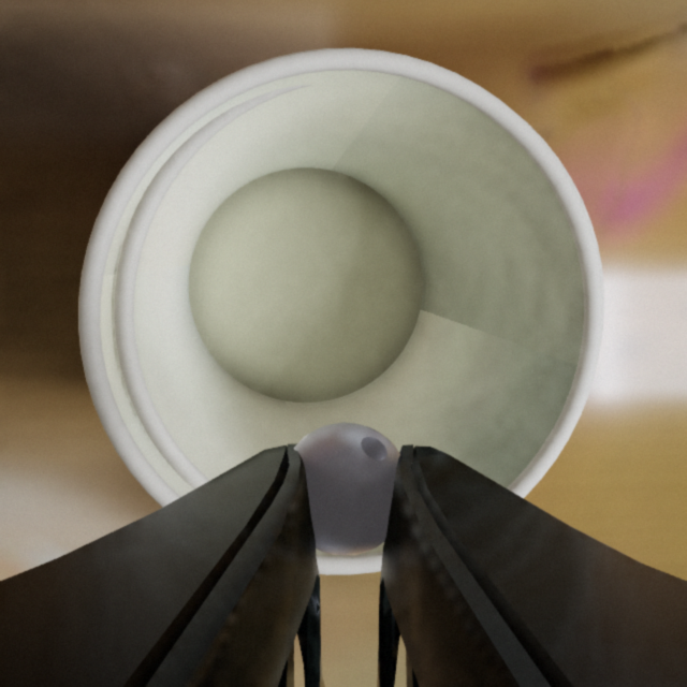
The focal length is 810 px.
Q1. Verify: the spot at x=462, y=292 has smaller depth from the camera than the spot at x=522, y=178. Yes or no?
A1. No

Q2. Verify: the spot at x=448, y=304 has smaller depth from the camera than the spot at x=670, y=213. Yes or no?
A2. Yes

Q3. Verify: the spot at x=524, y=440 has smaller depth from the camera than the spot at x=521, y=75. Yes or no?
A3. Yes

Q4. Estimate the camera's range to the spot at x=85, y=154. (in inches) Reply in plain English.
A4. Relative to the camera, the spot at x=85, y=154 sits at a depth of 7.0 in.

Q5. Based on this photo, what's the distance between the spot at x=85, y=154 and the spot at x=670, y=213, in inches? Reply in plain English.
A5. The spot at x=85, y=154 and the spot at x=670, y=213 sit about 5.5 in from each other.

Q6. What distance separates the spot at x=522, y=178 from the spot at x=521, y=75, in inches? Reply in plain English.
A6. The spot at x=522, y=178 and the spot at x=521, y=75 sit about 3.2 in from each other.

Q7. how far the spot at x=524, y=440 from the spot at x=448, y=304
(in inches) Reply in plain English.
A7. The estimated distance from the spot at x=448, y=304 to the spot at x=524, y=440 is 1.9 in.

